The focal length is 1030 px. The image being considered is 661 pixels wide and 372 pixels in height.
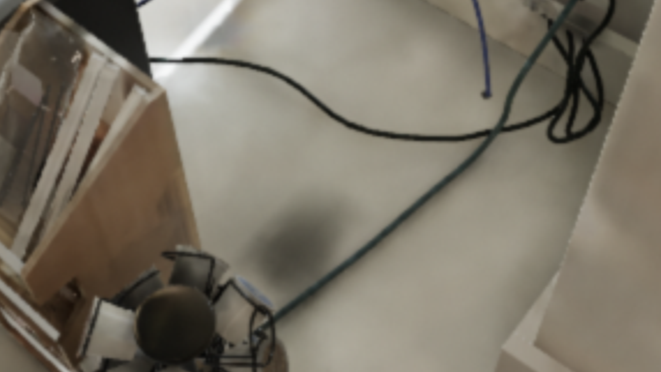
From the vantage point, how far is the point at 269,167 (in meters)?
1.308

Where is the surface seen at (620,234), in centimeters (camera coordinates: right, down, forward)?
(23.5, 3.9, 82.8)

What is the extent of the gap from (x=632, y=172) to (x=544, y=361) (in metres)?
0.345

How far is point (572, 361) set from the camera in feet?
3.386

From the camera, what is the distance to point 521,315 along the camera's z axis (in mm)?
1192

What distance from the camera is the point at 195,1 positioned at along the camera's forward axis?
1.466 m

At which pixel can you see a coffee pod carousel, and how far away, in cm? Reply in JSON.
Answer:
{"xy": [176, 324], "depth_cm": 81.7}

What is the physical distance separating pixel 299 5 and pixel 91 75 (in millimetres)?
611

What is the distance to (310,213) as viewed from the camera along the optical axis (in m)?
1.270

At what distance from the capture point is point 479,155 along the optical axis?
131.4 centimetres

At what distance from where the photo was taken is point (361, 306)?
3.940 ft

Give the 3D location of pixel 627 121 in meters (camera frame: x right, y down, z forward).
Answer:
(0.212, -0.046, 0.727)

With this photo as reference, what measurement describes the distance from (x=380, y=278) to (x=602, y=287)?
36.7 centimetres

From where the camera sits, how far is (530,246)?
124.2cm
